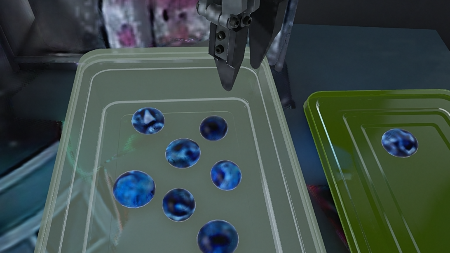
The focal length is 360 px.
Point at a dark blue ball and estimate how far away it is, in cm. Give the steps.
Location: (218, 125)
Opposite edges: (199, 128), (228, 128)
Size in pixels = 228 - 199 = 29 px
True size: about 2.5 cm
Depth = focal length * true size / size in pixels = 360 * 2.5 / 29 = 31.0 cm
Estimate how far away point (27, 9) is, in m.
0.398
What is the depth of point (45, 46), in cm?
38.3
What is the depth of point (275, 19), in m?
0.245
